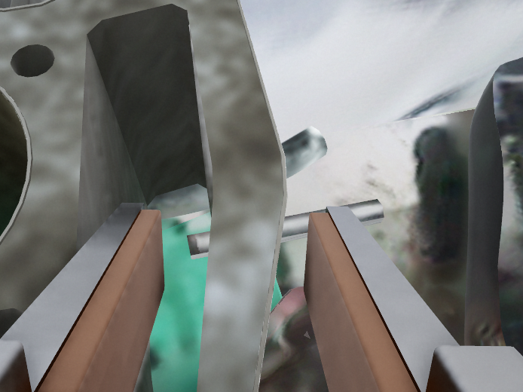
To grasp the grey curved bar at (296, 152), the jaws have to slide right.
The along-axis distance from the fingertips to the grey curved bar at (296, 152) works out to 11.3 cm.
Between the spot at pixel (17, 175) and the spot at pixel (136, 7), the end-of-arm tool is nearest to the spot at pixel (136, 7).
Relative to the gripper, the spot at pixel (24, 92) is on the left.
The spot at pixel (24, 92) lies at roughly 9.0 cm from the camera.
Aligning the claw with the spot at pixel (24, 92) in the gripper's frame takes 3.9 cm left and 2.5 cm up.
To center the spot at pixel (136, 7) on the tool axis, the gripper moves 2.0 cm left and 4.0 cm up.
